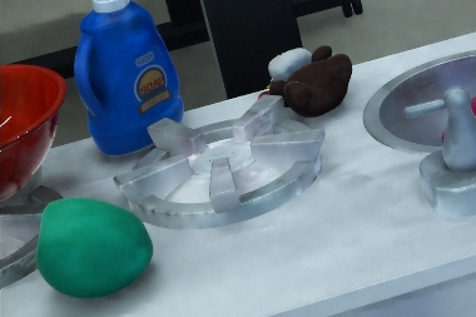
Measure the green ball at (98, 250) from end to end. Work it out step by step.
Actual size ≈ 6.8 cm
Opposite edges: (36, 241), (152, 259)
Size in pixels = √((152 - 36)² + (259 - 241)²) = 117 px
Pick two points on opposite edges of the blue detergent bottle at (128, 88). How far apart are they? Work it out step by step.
Actual size ≈ 9.9 cm
Opposite edges: (108, 12), (145, 147)
Size in pixels = √((145 - 108)² + (147 - 12)²) = 140 px
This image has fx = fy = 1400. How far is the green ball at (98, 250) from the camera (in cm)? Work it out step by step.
Distance from the camera = focal length · actual size / size in pixels = 1400 · 6.8 / 117 = 81.4 cm
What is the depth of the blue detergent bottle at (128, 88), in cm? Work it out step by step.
Distance from the camera = focal length · actual size / size in pixels = 1400 · 9.9 / 140 = 99.0 cm
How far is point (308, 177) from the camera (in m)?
0.89
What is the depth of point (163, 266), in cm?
82.9
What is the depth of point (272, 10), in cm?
126.1
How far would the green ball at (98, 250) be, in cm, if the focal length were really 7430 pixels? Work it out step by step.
Distance from the camera = focal length · actual size / size in pixels = 7430 · 6.8 / 117 = 431.8 cm
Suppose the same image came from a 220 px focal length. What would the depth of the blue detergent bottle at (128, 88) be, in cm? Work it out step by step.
Distance from the camera = focal length · actual size / size in pixels = 220 · 9.9 / 140 = 15.6 cm
